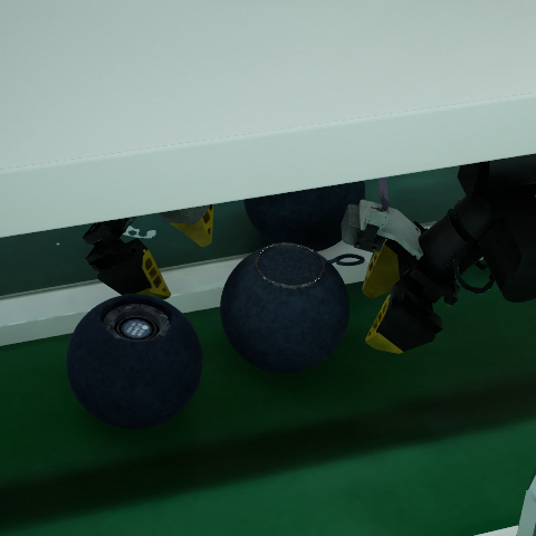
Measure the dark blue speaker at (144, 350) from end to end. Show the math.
Real size ≈ 12.9 cm
Edges: (86, 410), (182, 313)
Size in pixels = √((182 − 86)² + (410 − 313)²) = 136 px
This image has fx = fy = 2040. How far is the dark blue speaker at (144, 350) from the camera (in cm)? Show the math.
Distance from the camera = focal length × real size ÷ size in pixels = 2040 × 12.9 ÷ 136 = 193.5 cm
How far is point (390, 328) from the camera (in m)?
2.01
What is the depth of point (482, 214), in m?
2.00
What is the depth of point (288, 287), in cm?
200.2
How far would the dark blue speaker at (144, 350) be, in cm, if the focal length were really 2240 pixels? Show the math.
Distance from the camera = focal length × real size ÷ size in pixels = 2240 × 12.9 ÷ 136 = 212.5 cm
